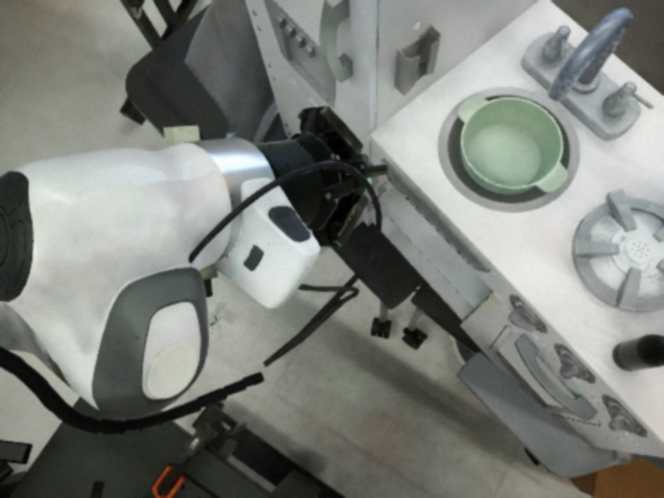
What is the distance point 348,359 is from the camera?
150.6 centimetres

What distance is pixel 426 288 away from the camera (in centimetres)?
111.9

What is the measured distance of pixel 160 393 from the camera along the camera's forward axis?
363 mm

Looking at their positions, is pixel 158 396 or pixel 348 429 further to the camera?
pixel 348 429

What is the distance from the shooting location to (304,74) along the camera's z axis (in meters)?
0.773

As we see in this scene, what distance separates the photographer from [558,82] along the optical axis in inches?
22.70

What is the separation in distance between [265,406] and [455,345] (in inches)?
20.54

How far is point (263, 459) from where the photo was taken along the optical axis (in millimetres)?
1386

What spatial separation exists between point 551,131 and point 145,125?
1.334 m

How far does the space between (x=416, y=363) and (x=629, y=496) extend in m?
0.562

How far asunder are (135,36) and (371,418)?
1354 mm

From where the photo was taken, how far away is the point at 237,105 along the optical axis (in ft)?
3.102

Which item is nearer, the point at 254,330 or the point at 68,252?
the point at 68,252

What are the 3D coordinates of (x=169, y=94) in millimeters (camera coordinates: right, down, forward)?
(-405, -385, 1423)

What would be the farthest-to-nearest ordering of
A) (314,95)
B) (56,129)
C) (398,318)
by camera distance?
1. (56,129)
2. (398,318)
3. (314,95)

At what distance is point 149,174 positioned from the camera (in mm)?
339

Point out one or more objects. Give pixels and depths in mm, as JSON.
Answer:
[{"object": "mint green container", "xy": [512, 143], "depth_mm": 725}, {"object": "tap knob", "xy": [555, 51], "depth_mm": 673}, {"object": "oven knob", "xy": [619, 416], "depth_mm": 630}, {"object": "tap spout", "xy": [611, 35], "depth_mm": 540}, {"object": "black bottle", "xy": [629, 353], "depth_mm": 571}]

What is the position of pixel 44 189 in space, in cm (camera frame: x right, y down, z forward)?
(-15.0, -3.1, 30.0)
